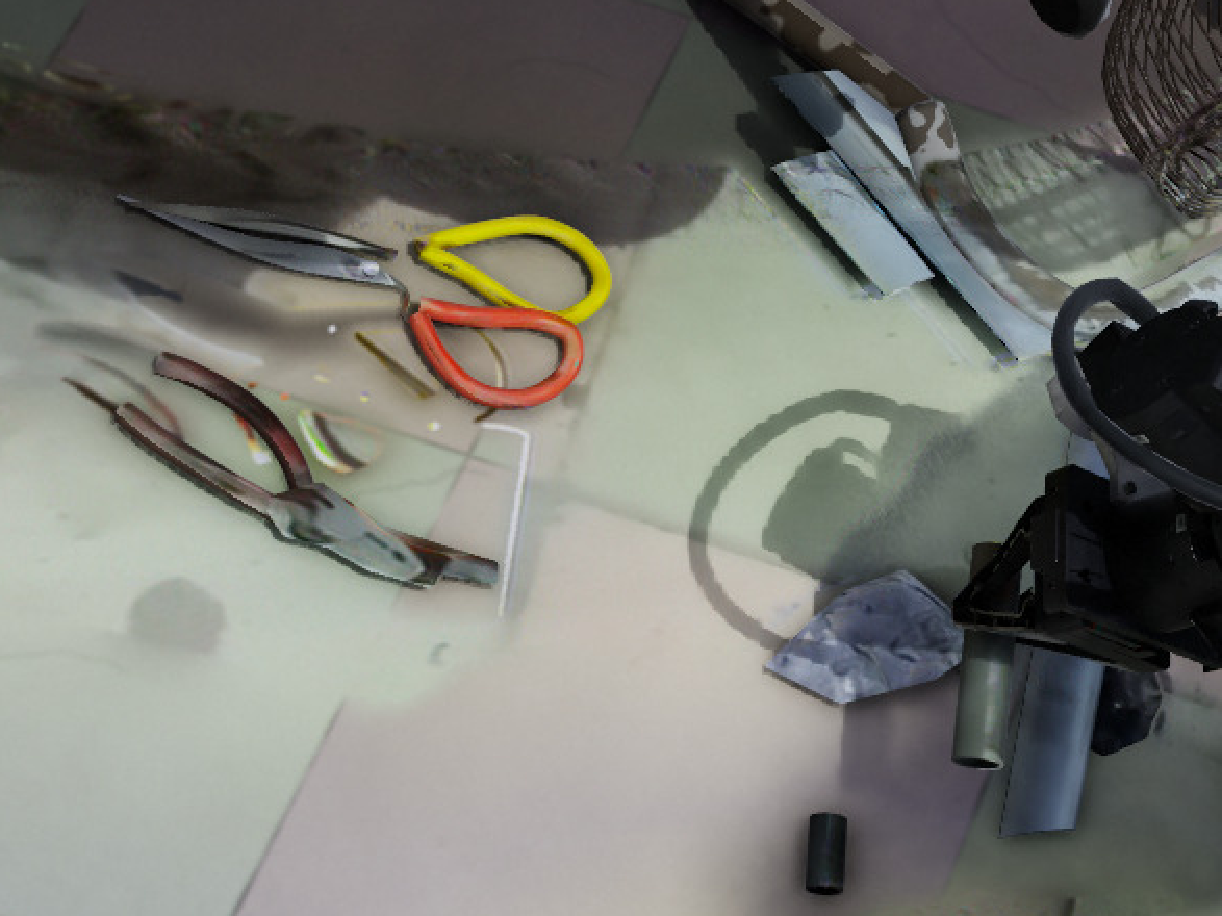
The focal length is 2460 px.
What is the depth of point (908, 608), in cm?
121.7
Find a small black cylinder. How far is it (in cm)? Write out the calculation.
Pixel: (829, 867)
Opposite edges: (824, 895), (828, 811)
Span in the image = sqrt((828 - 824)^2 + (895 - 811)^2) = 84 px
Physical span: about 4.0 cm
Depth = focal length * physical span / span in the image = 2460 * 4.0 / 84 = 117.1 cm
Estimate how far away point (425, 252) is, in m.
1.284
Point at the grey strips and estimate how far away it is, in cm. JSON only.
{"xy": [871, 150], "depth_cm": 132.3}
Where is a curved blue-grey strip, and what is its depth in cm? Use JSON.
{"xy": [1044, 796], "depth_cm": 119.4}
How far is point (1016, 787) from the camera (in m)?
1.199
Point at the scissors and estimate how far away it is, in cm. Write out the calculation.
Pixel: (461, 313)
Opposite edges: (418, 305), (588, 318)
Span in the image = sqrt((588 - 418)^2 + (318 - 305)^2) = 170 px
Physical span: about 9.0 cm
Depth = focal length * physical span / span in the image = 2460 * 9.0 / 170 = 130.2 cm
